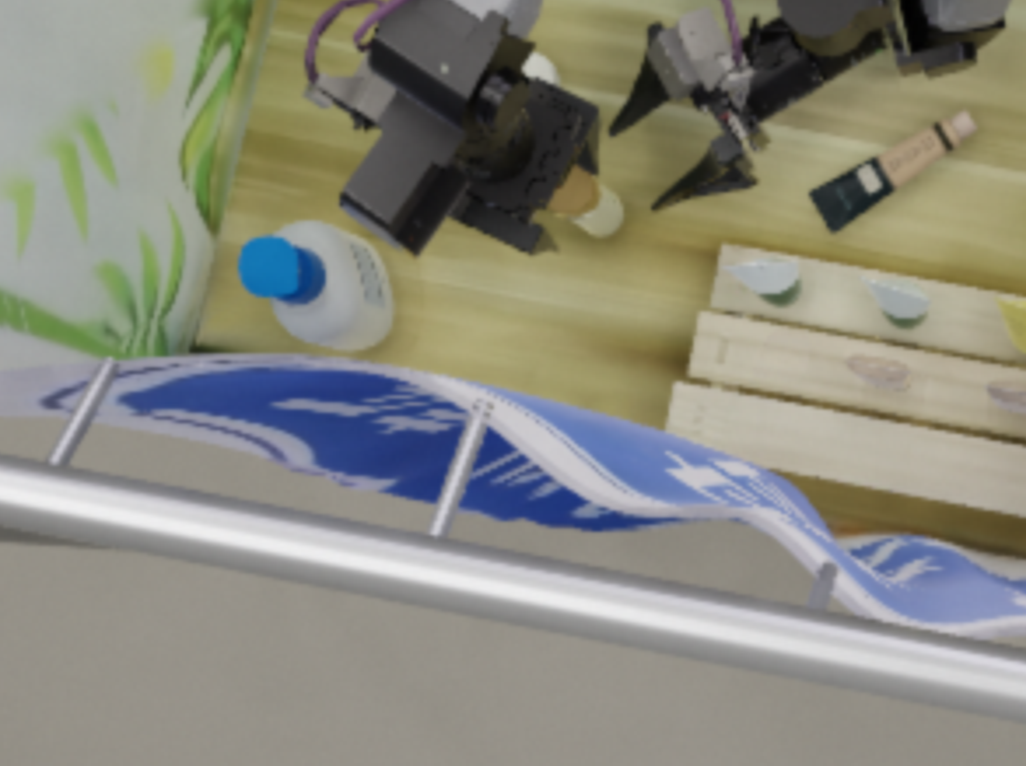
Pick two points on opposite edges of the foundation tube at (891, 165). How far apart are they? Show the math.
Physical size ≈ 13.5 cm
Opposite edges: (819, 214), (969, 114)
Apparent size = √((969 - 819)² + (214 - 114)²) = 180 px
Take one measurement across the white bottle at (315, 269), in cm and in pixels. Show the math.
Physical size ≈ 8.9 cm
Opposite edges: (315, 220), (315, 342)
Apparent size = 342 - 220 = 122 px
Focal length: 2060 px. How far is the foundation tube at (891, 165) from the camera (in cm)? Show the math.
Depth = focal length · physical size / apparent size = 2060 · 13.5 / 180 = 154.5 cm
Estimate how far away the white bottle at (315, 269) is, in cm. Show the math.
Depth = focal length · physical size / apparent size = 2060 · 8.9 / 122 = 150.3 cm
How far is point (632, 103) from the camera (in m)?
1.480
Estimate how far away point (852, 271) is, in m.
1.529
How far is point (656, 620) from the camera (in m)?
0.545
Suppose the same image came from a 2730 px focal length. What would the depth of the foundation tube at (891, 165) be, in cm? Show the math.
Depth = focal length · physical size / apparent size = 2730 · 13.5 / 180 = 204.8 cm
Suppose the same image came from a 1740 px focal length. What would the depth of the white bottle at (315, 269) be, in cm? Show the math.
Depth = focal length · physical size / apparent size = 1740 · 8.9 / 122 = 126.9 cm
